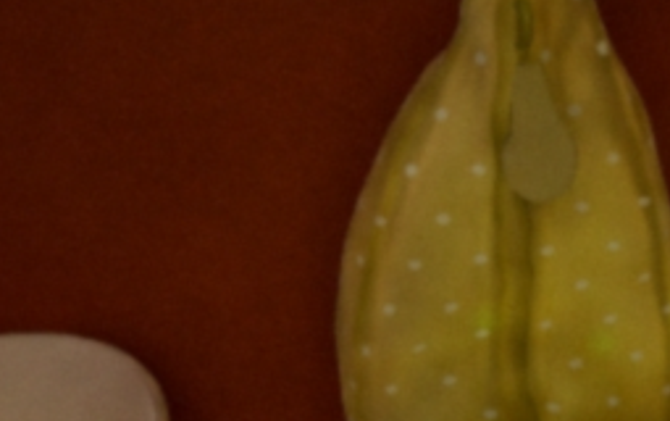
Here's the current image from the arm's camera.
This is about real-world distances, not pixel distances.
Distance between the point at (652, 343) and the point at (421, 122) please
A rough figure will do. Answer in a sentence. distance from the point at (652, 343) to the point at (421, 122) is roughly 7 centimetres
Check which of the point at (140, 32) and the point at (537, 72) is farther from the camera. Answer in a sentence. Out of the point at (140, 32) and the point at (537, 72), the one further from the camera is the point at (140, 32).
Tell me the distance from the viewpoint to the point at (206, 335). A rough figure will do. Answer in a sentence. The point at (206, 335) has a depth from the camera of 26 centimetres.
what depth is the point at (463, 303) at
A rough figure will do. Answer in a sentence. The distance from the camera to the point at (463, 303) is 21 centimetres.
Is the gap between the camera and the point at (400, 211) smaller than 10 centimetres? (Y/N) N
Roughly how far is the point at (463, 303) from the point at (537, 72) in the actual scene? A rough figure will do. Answer in a sentence. In the real scene, the point at (463, 303) and the point at (537, 72) are separated by 5 centimetres, point to point.
